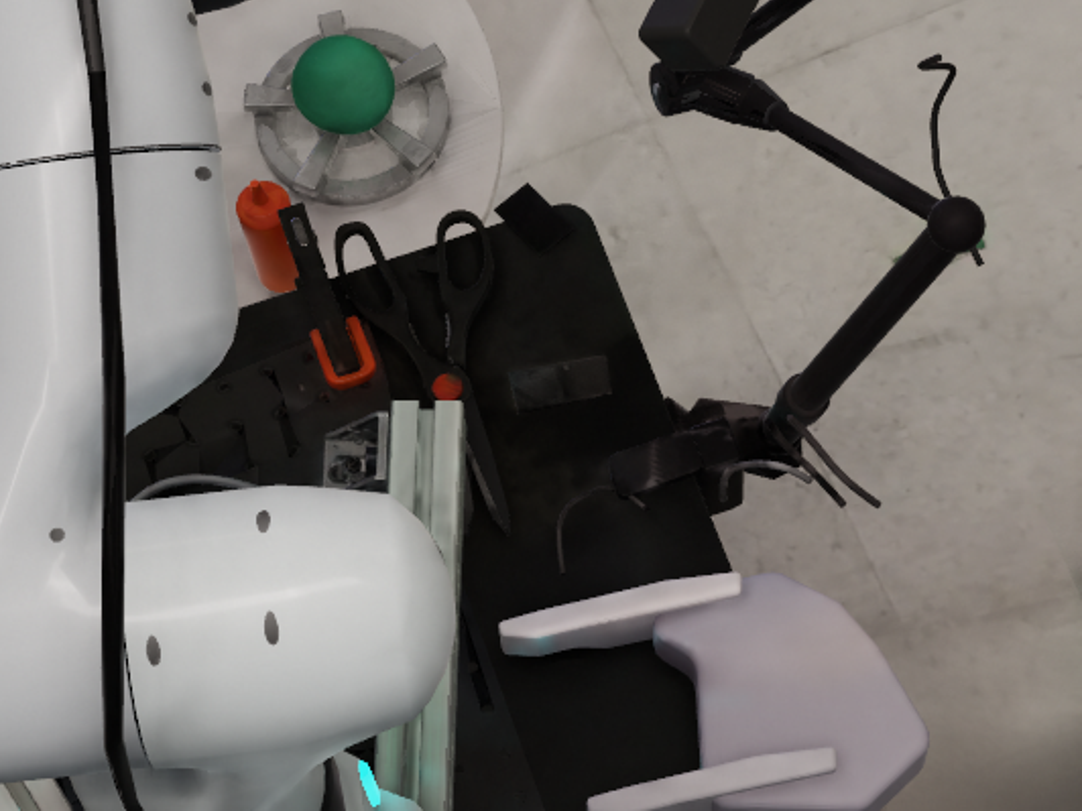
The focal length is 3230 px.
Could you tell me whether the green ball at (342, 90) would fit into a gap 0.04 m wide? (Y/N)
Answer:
N.
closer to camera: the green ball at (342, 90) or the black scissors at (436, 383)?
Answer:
The black scissors.
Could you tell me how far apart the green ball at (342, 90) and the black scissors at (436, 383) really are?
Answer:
Around 0.37 m.
